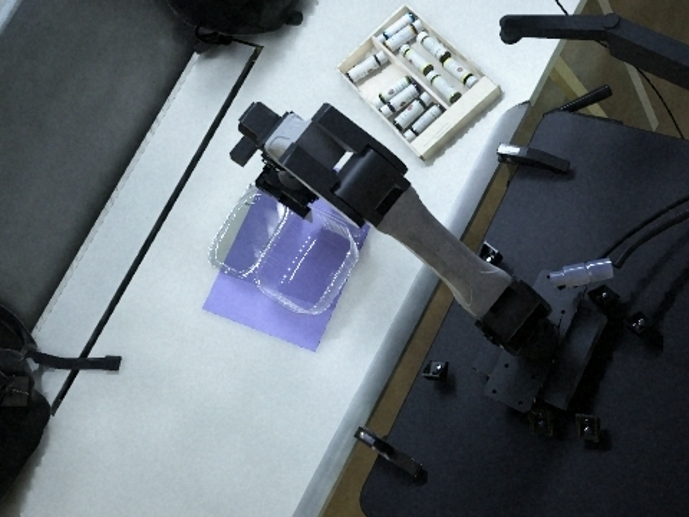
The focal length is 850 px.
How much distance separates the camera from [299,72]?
1670mm

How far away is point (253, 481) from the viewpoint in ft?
4.542

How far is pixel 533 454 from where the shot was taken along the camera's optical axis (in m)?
1.176

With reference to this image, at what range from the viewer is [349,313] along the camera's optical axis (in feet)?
4.668

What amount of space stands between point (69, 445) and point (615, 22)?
1184 mm

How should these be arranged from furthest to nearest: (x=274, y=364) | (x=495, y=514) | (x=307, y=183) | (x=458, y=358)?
(x=274, y=364) > (x=458, y=358) > (x=495, y=514) > (x=307, y=183)

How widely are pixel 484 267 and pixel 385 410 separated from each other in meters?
1.131

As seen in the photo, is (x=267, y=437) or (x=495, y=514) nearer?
(x=495, y=514)

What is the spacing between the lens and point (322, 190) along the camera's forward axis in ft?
3.170

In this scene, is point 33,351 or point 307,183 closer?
point 307,183

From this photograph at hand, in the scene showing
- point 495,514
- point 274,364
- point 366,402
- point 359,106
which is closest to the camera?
point 495,514

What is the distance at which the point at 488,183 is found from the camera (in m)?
1.414

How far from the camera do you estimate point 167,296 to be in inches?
63.17

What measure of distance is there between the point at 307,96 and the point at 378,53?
0.164 meters

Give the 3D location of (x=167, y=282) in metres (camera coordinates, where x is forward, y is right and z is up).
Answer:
(1.618, -0.341, -0.046)

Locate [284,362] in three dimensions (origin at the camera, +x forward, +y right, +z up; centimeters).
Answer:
(144.2, -10.2, -17.8)

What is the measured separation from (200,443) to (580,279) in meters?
0.715

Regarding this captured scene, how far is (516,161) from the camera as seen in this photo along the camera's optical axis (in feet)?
4.347

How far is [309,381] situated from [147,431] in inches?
13.00

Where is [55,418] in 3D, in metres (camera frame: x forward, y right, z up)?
(1.612, -0.555, -0.307)

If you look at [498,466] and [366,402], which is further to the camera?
[366,402]

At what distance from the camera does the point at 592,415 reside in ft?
3.669

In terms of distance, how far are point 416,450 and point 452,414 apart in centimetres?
7.5
